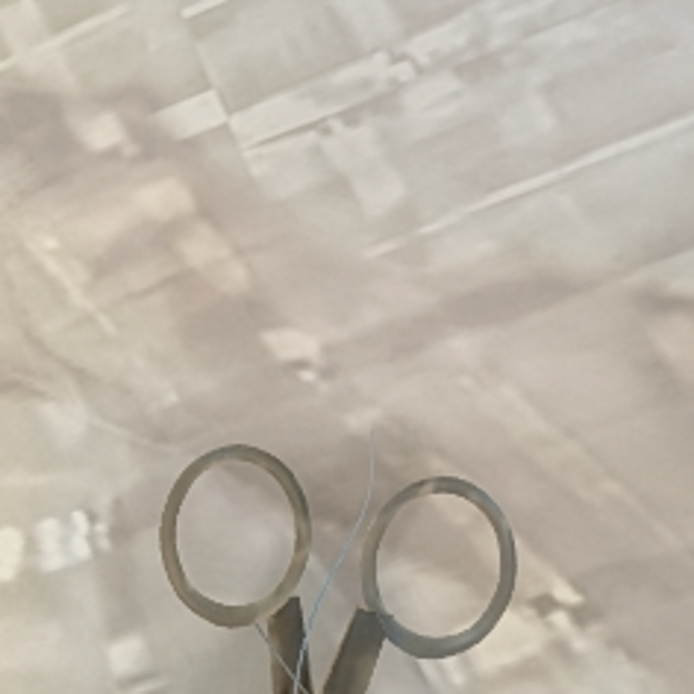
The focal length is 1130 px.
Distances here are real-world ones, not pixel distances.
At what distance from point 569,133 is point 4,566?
0.349 feet

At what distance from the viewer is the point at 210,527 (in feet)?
0.555

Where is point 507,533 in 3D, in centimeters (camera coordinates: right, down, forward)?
(2.3, 2.7, 16.5)

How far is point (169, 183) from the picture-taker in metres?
0.171

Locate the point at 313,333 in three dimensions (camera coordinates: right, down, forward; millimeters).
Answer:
(-5, -2, 170)

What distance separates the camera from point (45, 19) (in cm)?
17.3

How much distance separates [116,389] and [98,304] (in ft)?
0.043

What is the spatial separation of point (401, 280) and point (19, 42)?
71 mm

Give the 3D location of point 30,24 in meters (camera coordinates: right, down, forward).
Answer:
(-0.050, -0.051, 0.173)

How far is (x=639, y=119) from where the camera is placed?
0.169 metres

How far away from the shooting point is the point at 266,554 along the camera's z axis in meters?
0.169

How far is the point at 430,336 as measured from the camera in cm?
16.9

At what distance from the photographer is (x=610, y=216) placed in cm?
16.9

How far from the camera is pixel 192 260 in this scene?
0.560 feet

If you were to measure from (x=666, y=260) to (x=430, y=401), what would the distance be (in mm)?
41

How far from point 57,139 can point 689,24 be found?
3.89 inches

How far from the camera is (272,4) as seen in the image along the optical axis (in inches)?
6.78

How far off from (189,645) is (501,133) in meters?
0.089
